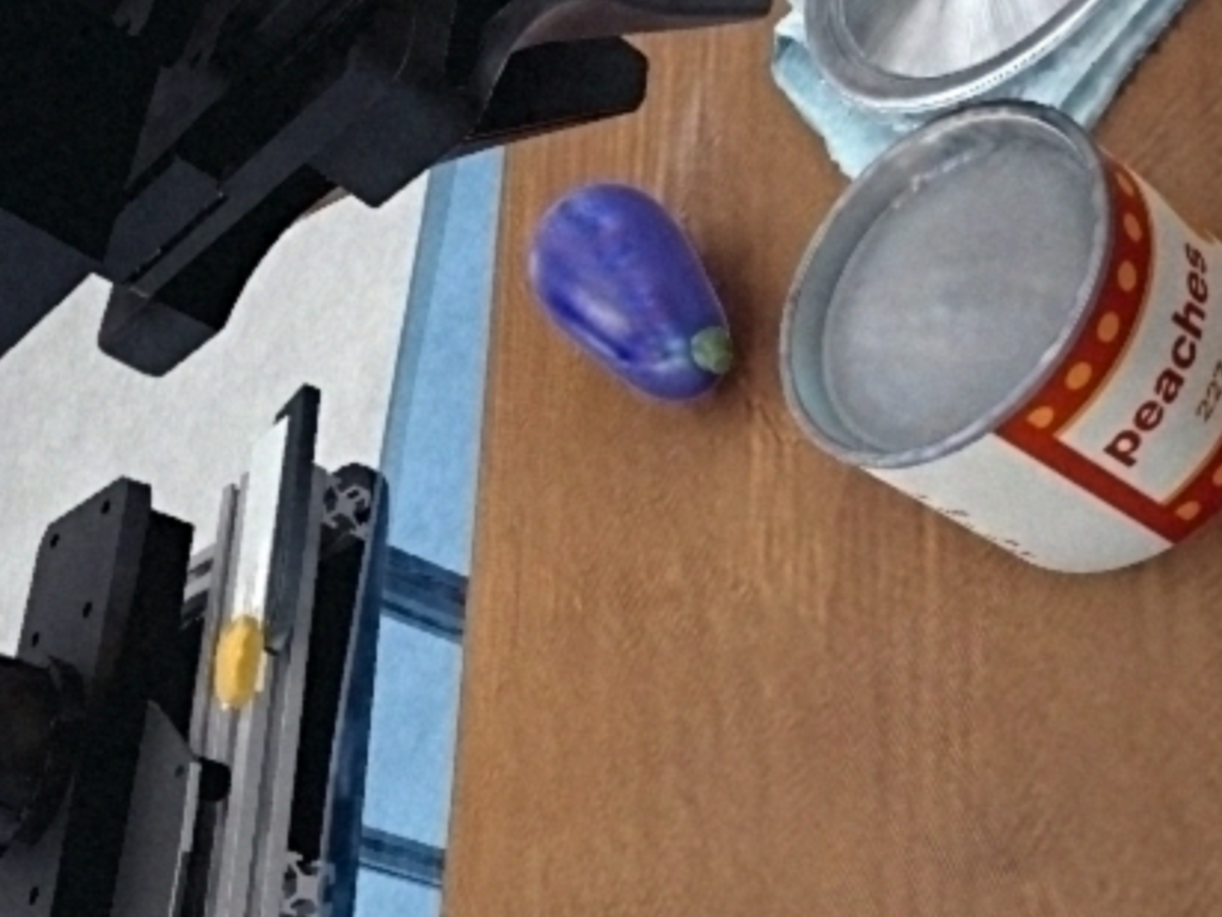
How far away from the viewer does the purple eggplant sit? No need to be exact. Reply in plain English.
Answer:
It's roughly 15 in from the lens.
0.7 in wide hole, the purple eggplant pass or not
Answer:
No.
